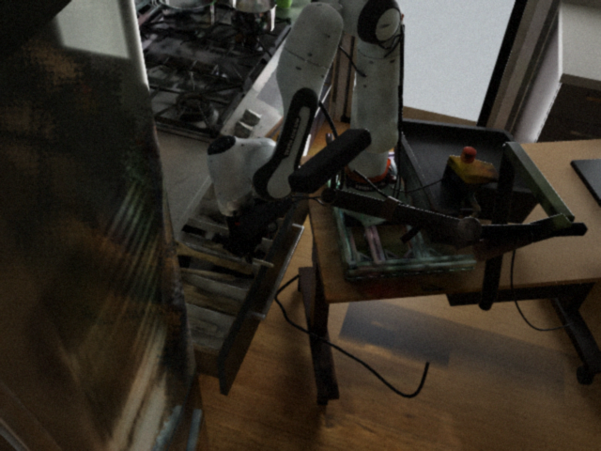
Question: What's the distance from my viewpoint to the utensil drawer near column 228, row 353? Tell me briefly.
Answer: 1.29 m from the camera.

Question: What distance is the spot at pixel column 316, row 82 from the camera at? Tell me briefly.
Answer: 1.20 m or so.

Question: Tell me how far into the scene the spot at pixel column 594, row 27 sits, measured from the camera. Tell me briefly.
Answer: Close to 2.35 m.

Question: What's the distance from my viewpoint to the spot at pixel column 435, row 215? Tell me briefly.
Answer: Roughly 0.95 m from the viewpoint.

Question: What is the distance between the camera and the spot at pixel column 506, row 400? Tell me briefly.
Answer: Estimated at 2.16 m.

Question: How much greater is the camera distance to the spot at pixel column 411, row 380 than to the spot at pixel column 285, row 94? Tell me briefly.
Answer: Around 1.01 m, I think.

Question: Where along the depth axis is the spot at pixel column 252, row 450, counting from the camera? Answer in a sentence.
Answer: The depth is 1.99 m.

